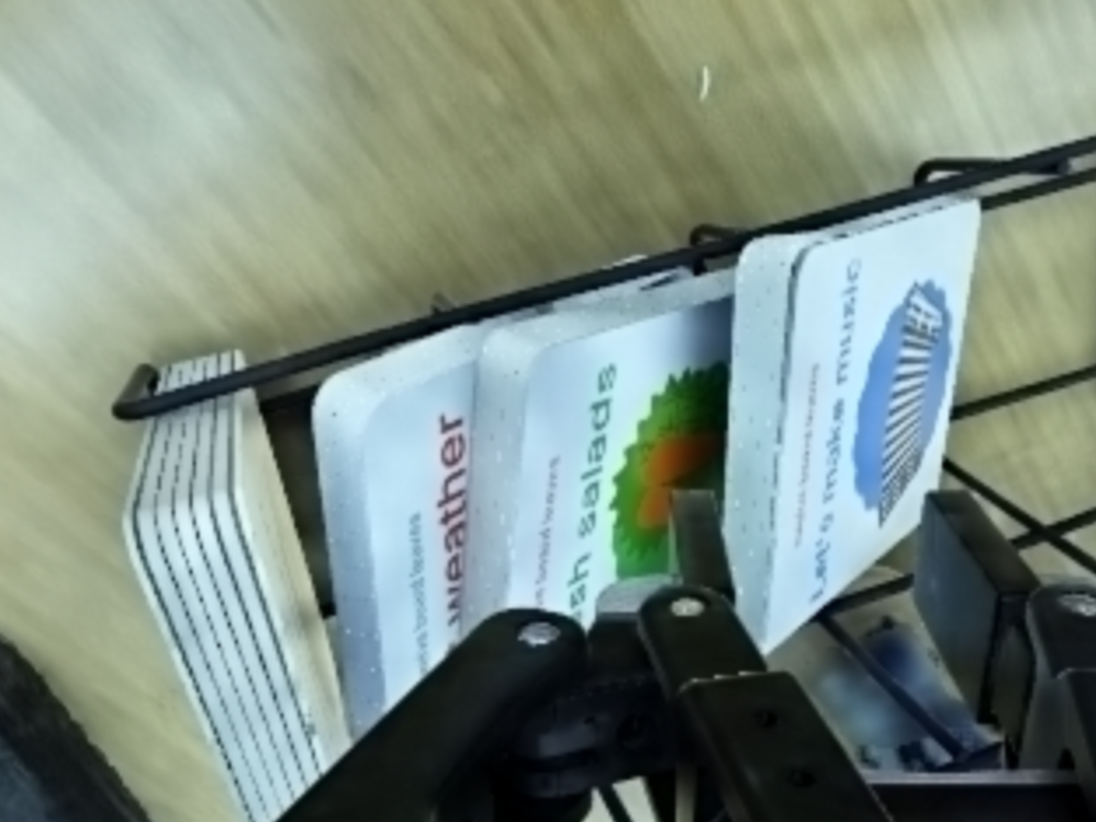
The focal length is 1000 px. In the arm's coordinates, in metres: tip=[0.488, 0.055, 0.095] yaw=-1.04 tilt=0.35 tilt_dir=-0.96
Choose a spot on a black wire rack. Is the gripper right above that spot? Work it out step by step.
Black wire rack: pixel (127, 397)
Where the gripper would land: (677, 435)
Error right in the image ≈ -0.110 m
Error up in the image ≈ 0.020 m
Image right, in the arm's axes = (cos(yaw), sin(yaw)) = (cos(-1.04), sin(-1.04)) = (0.506, -0.862)
Image up, in the arm's axes = (-sin(yaw), cos(yaw)) = (0.862, 0.506)
Move = error right × image right + error up × image up = -0.110 × (0.506, -0.862) + 0.020 × (0.862, 0.506) = (-0.038, 0.105) m
New position = tip + move = (0.488, 0.055) + (-0.038, 0.105) = (0.450, 0.160) m
Length of the move = √((-0.038)² + 0.105²) = 0.112 m
Lined up (within 0.02 m)? 0.112 ≥ 0.02, so no
